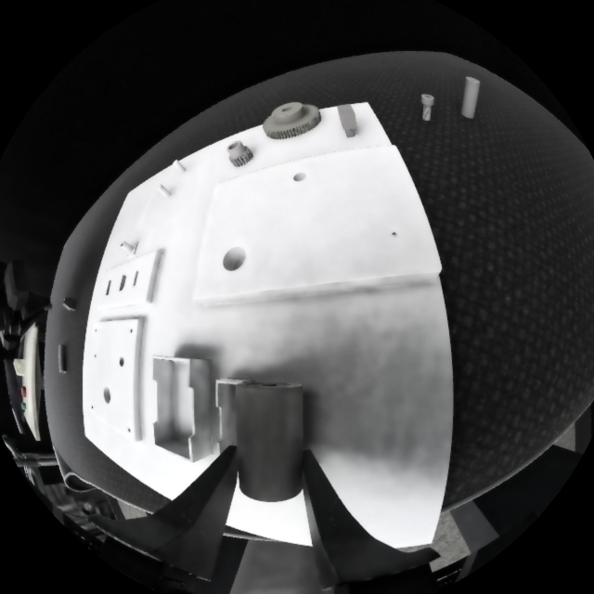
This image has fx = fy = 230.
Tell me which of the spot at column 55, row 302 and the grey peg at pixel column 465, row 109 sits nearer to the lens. the grey peg at pixel column 465, row 109
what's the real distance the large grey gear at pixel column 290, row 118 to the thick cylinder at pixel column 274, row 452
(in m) 0.257 m
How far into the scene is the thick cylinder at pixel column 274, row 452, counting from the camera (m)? 0.080 m
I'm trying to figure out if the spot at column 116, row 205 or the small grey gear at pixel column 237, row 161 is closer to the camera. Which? the small grey gear at pixel column 237, row 161
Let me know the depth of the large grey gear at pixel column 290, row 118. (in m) 0.171 m
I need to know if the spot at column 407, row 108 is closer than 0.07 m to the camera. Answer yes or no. no
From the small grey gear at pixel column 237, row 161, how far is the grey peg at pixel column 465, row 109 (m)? 0.257 m
